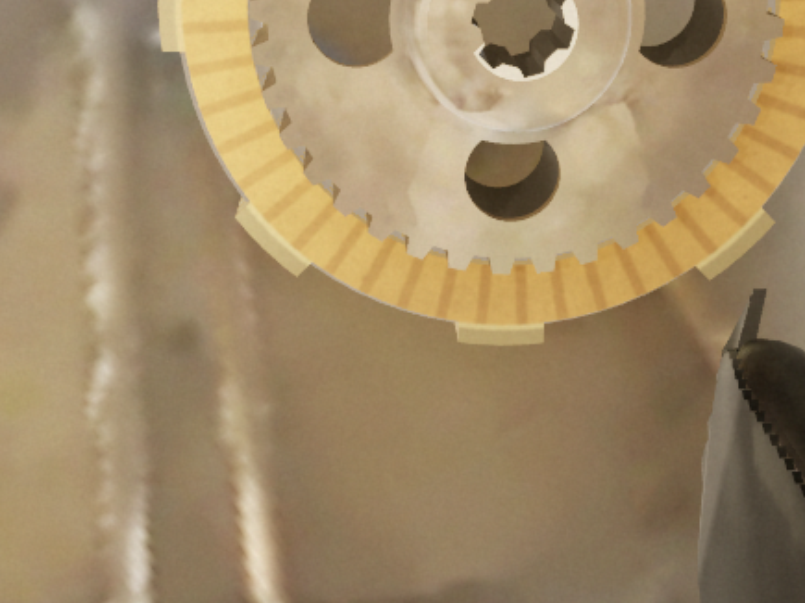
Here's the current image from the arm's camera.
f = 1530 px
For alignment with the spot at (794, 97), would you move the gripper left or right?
right
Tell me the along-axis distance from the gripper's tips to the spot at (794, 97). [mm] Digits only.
159
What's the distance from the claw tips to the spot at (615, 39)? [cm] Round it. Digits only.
17
